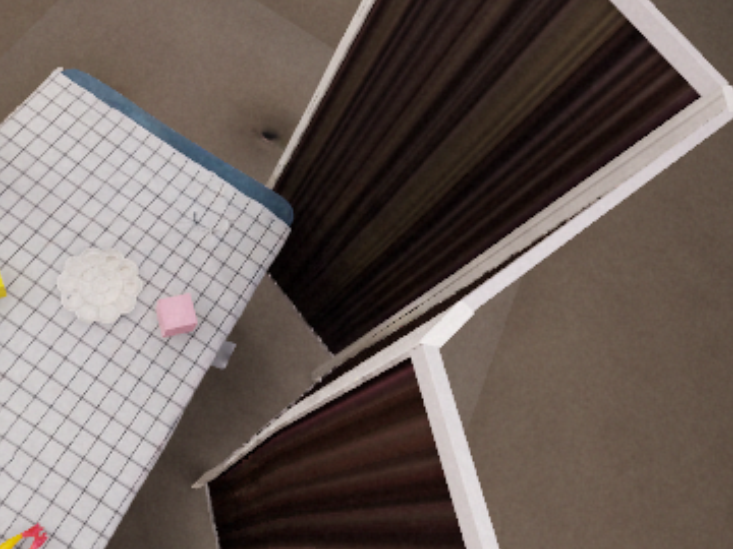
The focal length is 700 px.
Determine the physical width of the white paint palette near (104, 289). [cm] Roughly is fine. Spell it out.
Eighteen centimetres
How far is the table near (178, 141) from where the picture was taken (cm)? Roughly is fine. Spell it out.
One hundred seventy-five centimetres
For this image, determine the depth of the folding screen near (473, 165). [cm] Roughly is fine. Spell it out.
One hundred twenty-seven centimetres
